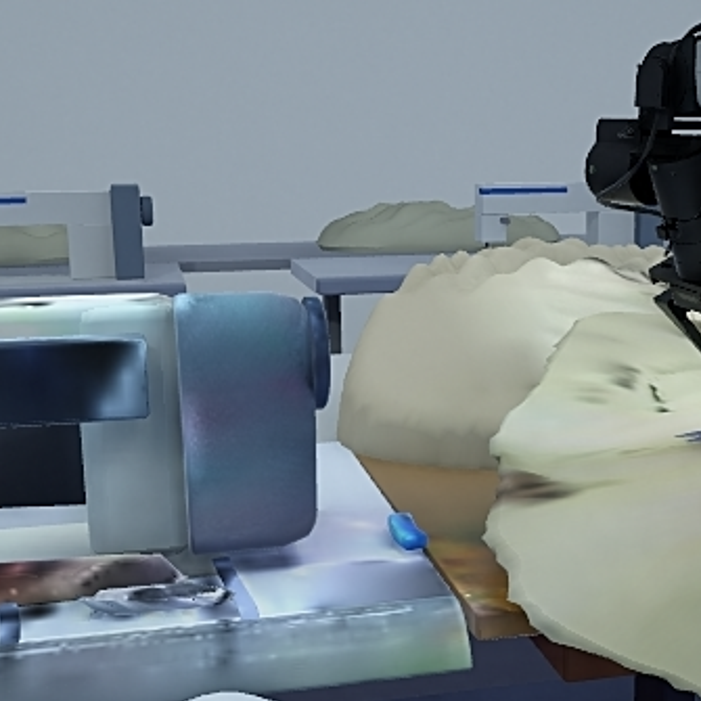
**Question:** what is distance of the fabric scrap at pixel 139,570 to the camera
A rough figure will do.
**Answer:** 97 centimeters.

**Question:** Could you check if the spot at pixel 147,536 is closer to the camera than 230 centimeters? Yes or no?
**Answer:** Yes.

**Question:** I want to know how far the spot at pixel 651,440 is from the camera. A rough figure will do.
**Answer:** 111 centimeters.

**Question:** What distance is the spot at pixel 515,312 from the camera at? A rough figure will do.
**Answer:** 154 centimeters.

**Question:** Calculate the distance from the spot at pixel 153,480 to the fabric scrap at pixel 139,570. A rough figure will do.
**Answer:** 9 centimeters.

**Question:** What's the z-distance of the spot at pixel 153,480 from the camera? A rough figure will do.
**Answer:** 103 centimeters.

